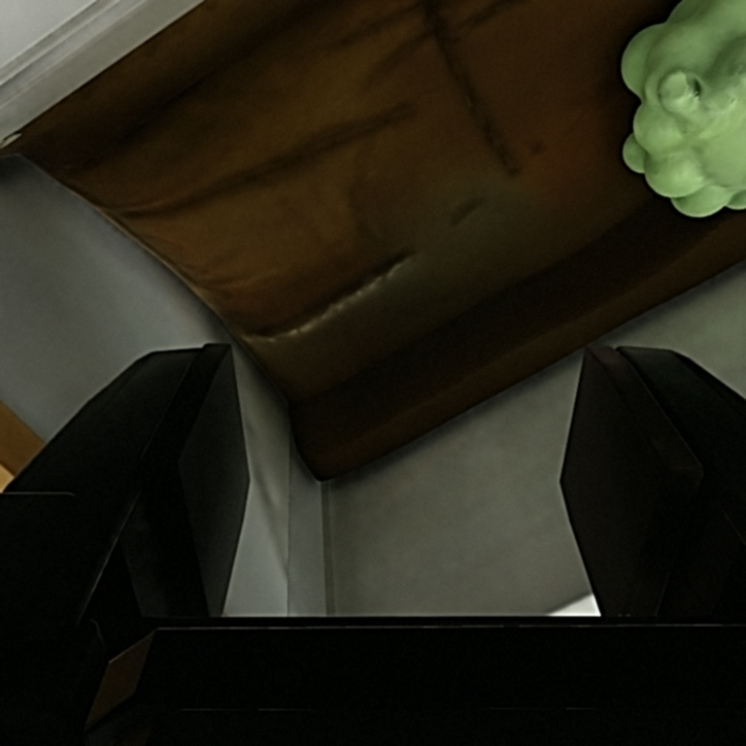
Quick sanity check: is the surface at x=719, y=359 closer than 60 mm to the end effector tips? Reply YES or NO.
Answer: NO.
How far must the arm move sideways so the gripper is aligned with the surface at x=80, y=165? (in millimetres)
Answer: left: 76
Find the left/right offset of the surface at x=359, y=66 relative to the tips of the gripper. (in millimetres)
Answer: left: 8
What is the remaining forward travel for the fingers to reach the surface at x=80, y=165? (in millimetres)
Answer: 89
What forward distance along the tool axis separates the fingertips from the surface at x=359, y=66? (in millimetres)
Answer: 102
